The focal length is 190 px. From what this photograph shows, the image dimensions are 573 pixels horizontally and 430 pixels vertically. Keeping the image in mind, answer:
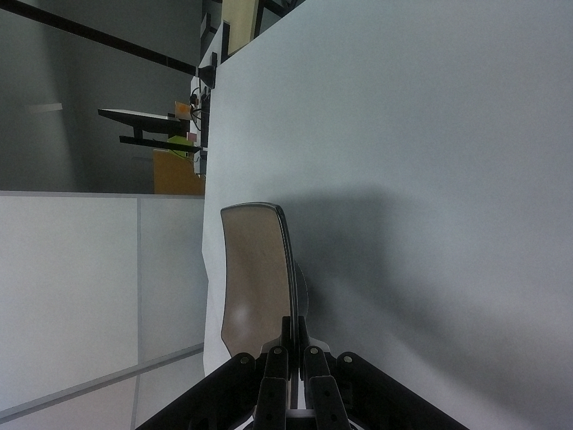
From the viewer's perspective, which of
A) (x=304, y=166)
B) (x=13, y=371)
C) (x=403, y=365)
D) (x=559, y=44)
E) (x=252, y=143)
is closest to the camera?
(x=559, y=44)

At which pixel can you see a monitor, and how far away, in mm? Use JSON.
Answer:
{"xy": [145, 122], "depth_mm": 902}

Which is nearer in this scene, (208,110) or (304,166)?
(304,166)

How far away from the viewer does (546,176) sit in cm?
8.2

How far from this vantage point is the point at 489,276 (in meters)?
0.098

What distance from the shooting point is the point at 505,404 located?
0.308 feet

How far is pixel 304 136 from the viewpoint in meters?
0.228

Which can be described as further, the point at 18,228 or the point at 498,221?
the point at 18,228

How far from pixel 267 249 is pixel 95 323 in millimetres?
1331

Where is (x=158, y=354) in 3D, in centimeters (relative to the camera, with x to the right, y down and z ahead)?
(-74.7, 80.9, 109.6)

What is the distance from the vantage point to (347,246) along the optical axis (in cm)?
17.6

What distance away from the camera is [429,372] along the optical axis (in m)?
0.121

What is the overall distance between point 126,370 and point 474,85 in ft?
5.279

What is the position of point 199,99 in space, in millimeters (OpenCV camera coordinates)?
(-409, -540, 885)

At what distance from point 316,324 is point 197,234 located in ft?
4.055

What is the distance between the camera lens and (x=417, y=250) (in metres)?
0.126

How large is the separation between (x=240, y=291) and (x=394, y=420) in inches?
9.34

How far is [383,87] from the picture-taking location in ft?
0.473
